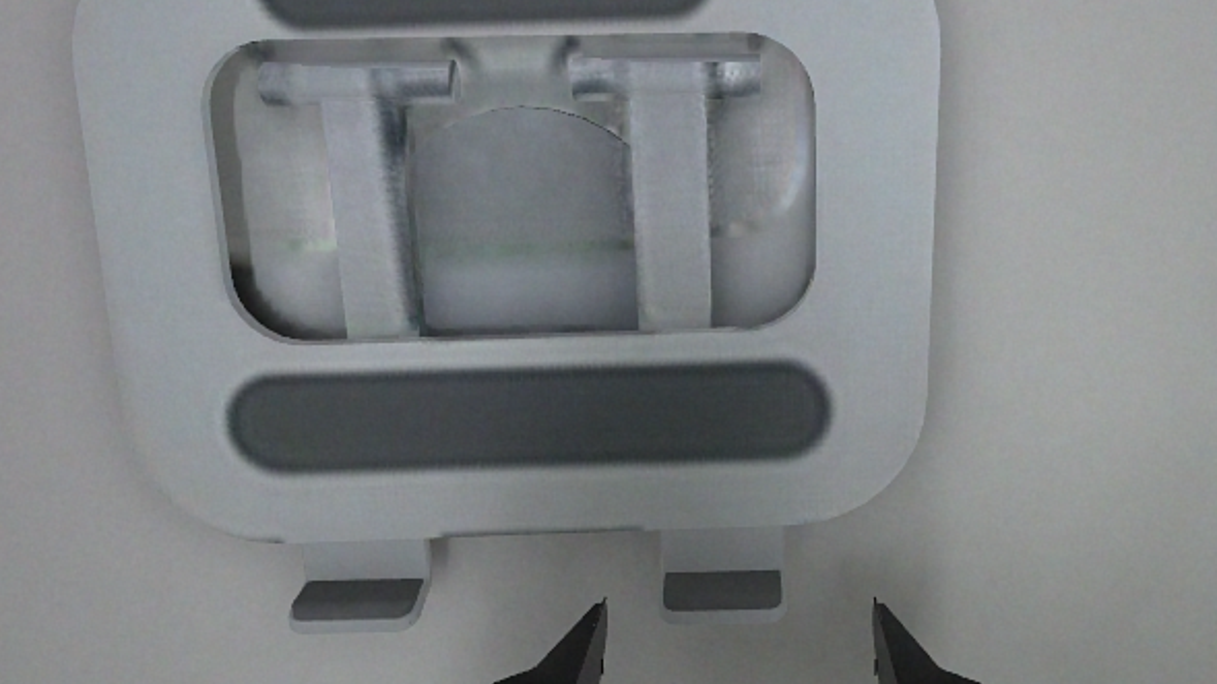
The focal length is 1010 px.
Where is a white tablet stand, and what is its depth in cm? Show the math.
Pixel: (443, 106)
Endpoints: (99, 254), (933, 240)
Apparent size = sqrt((933 - 99)**2 + (254 - 240)**2) = 834 px
True size ~ 15.2 cm
Depth = focal length * true size / apparent size = 1010 * 15.2 / 834 = 18.4 cm
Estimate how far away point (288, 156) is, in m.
0.192
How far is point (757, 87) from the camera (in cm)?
18.1
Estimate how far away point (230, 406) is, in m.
0.190
